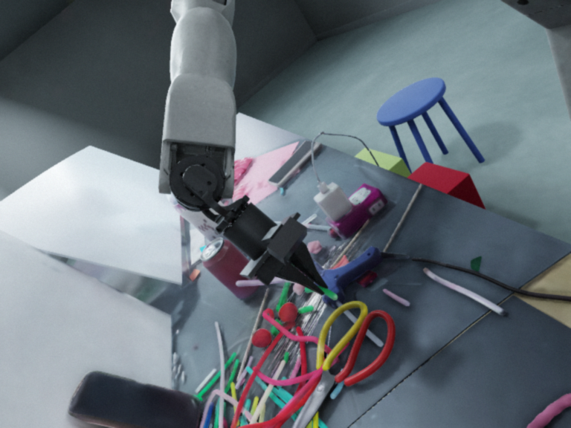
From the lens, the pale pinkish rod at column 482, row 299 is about 382 millimeters away.
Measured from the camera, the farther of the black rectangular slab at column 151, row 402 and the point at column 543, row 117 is the point at column 543, row 117.
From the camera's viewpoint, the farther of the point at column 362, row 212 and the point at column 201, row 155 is the point at column 362, row 212.
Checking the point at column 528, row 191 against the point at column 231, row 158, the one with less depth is the point at column 231, row 158.
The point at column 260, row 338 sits 528 millimeters from the camera.
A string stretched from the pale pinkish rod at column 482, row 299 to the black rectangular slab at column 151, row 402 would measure 459 millimeters.
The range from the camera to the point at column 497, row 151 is 1670 millimeters.
